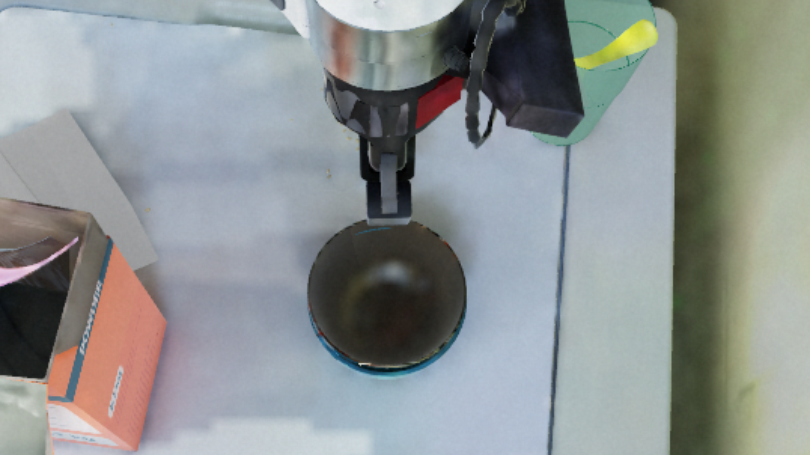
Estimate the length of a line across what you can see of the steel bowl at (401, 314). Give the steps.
True size: about 11.7 cm
Edges: (307, 293), (466, 293)
Size in pixels = 466 - 307 = 159 px
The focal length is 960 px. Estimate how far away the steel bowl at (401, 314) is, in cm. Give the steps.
Depth = focal length * true size / size in pixels = 960 * 11.7 / 159 = 70.6 cm
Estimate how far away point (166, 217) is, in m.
0.783
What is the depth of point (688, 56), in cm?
101.2
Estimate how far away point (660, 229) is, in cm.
79.5
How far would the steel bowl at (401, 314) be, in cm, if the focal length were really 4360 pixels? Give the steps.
Depth = focal length * true size / size in pixels = 4360 * 11.7 / 159 = 320.8 cm
